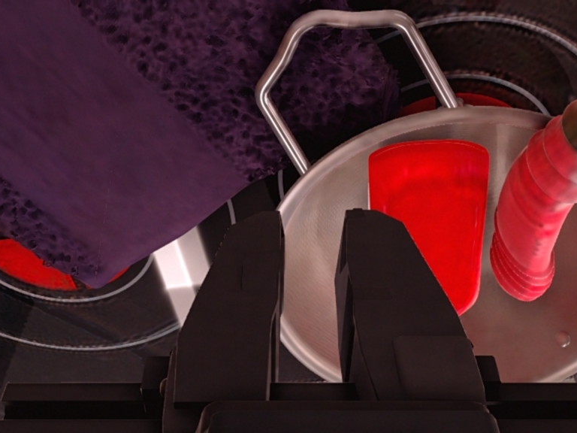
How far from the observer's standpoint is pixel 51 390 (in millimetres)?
104

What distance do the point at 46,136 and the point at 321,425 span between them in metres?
0.114

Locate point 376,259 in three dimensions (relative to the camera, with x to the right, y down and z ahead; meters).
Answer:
(0.015, 0.007, 0.117)

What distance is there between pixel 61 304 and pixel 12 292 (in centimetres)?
1.6

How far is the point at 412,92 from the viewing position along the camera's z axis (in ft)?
0.567

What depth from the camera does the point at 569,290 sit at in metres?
0.195

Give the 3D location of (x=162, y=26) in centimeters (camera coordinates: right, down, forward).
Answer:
(-2.6, -3.9, 14.0)

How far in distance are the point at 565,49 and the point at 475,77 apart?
2.2cm

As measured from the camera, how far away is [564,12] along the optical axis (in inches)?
6.31

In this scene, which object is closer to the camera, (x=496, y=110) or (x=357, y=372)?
(x=357, y=372)

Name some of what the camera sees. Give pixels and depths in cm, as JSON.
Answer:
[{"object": "spoon", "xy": [539, 208], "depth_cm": 14.5}]

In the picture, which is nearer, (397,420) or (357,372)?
(397,420)

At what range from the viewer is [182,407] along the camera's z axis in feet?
0.304

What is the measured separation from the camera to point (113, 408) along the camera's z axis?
104 mm

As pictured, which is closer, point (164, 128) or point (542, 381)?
point (164, 128)

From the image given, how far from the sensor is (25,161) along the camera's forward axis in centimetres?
15.9

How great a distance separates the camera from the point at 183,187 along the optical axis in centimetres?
16.5
